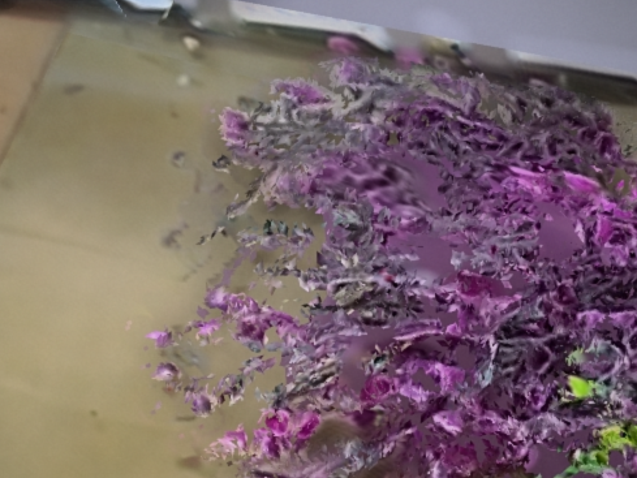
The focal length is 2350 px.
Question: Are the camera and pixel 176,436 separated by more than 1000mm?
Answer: No.

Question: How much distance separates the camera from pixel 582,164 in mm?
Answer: 832mm from the camera.

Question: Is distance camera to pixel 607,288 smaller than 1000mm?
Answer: Yes.

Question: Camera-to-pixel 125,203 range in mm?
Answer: Approximately 835mm.

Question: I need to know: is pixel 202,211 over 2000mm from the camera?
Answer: No.

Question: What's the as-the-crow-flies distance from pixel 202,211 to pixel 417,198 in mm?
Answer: They're about 81mm apart.

